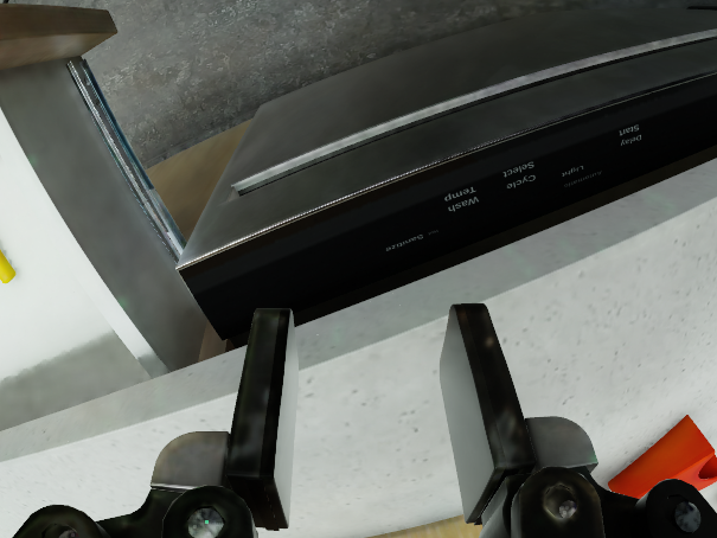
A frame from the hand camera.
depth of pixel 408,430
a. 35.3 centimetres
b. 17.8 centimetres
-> b
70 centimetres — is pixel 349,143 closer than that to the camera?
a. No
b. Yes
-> b
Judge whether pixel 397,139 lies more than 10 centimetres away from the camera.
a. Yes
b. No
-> a
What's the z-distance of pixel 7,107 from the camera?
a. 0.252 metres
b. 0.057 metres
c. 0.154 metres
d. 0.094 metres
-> c
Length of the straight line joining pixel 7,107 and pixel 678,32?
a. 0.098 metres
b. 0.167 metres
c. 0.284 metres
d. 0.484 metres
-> d
